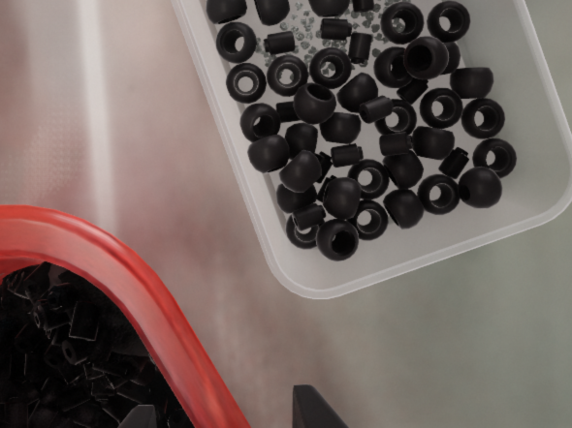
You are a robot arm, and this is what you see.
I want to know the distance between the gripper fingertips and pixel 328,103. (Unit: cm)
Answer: approximately 18.2 cm
